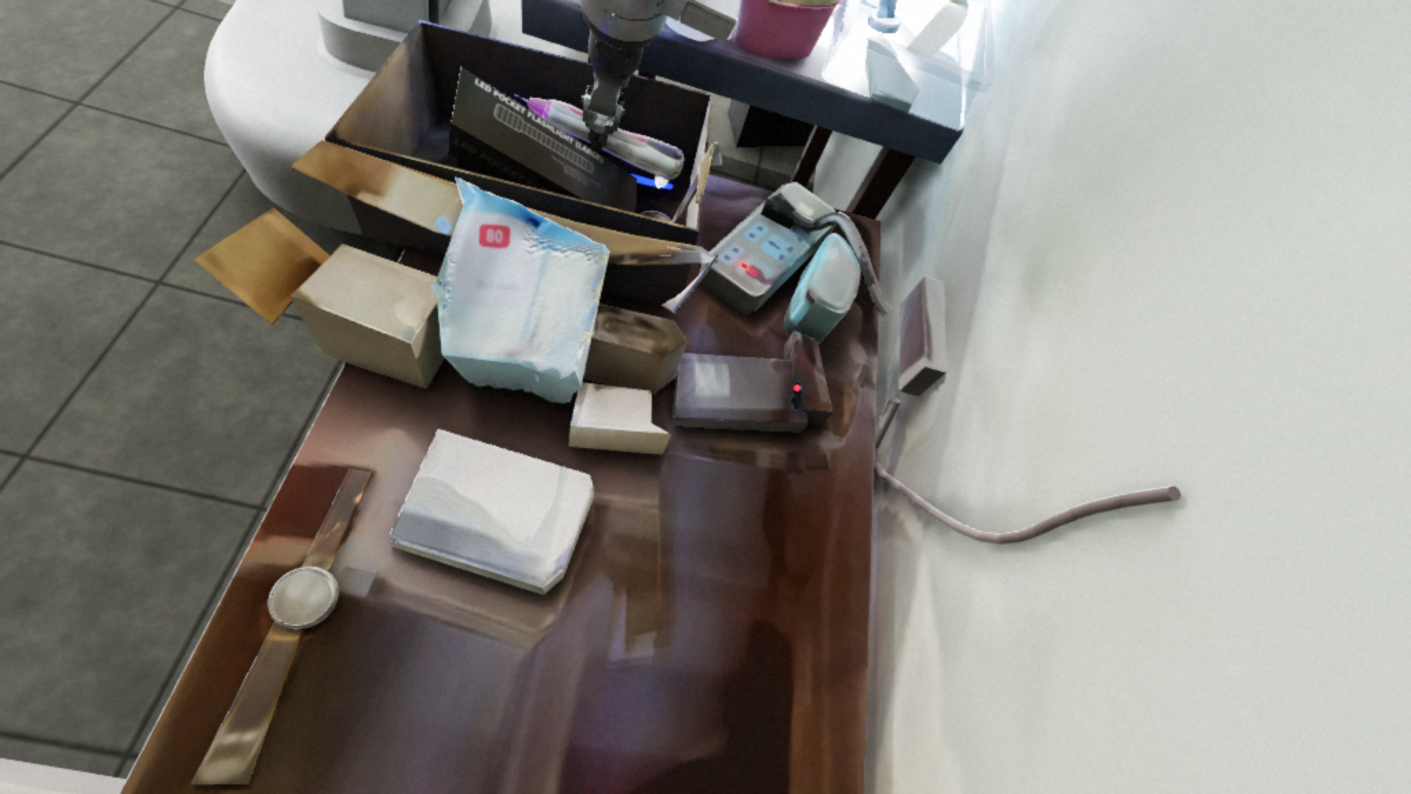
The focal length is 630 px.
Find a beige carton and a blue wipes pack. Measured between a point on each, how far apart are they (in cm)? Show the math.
Beige carton: at (361, 312), depth ≈ 51.7 cm
Blue wipes pack: at (513, 326), depth ≈ 54.1 cm
Difference across the image ≈ 11.7 cm
Depth difference = 54.1 - 51.7 = 2.4 cm
Distance = √(difference across the image² + depth difference²) = √(11.7² + 2.4²) = 11.9 cm
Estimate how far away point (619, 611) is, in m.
0.539
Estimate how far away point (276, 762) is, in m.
0.442
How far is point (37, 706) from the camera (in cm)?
76.7
